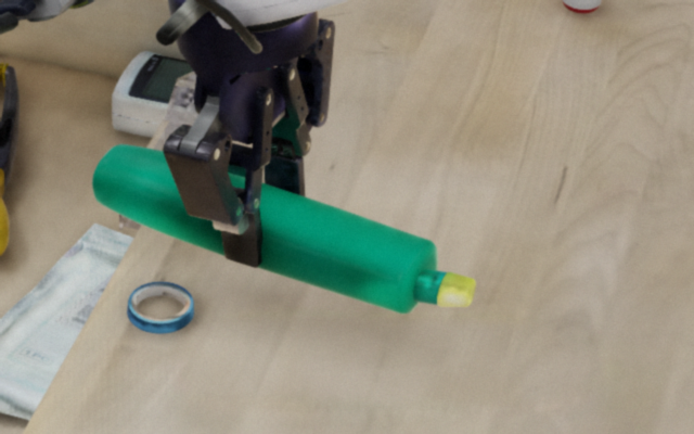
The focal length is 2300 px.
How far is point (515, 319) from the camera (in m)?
1.295
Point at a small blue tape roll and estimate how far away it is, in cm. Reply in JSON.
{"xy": [159, 328], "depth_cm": 127.0}
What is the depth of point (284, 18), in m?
1.063
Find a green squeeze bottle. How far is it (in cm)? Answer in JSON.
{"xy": [352, 262], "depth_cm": 119.2}
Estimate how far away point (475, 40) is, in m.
1.510
